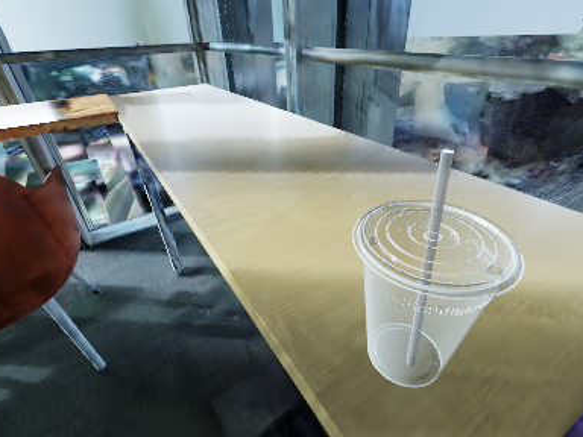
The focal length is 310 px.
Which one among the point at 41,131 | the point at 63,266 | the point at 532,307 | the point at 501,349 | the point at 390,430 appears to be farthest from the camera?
the point at 41,131

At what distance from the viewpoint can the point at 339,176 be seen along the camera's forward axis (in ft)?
1.83

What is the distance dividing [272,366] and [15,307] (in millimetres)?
735

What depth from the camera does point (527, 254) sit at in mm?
356

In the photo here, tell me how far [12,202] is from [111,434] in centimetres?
69.3

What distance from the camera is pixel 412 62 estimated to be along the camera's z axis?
0.65 metres

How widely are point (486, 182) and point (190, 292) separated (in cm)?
119.7

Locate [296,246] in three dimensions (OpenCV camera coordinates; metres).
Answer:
(0.007, 0.035, 0.387)

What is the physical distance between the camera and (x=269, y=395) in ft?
3.13

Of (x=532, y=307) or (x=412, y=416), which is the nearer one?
(x=412, y=416)

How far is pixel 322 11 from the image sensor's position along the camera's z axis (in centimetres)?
92.7

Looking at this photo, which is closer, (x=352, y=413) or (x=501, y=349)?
(x=352, y=413)

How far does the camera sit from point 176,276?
1432mm

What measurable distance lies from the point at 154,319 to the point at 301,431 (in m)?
0.71

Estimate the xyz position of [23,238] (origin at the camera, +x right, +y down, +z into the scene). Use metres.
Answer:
(-0.634, 0.048, 0.732)

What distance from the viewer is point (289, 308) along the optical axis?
0.30 metres

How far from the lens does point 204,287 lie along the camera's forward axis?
4.481ft
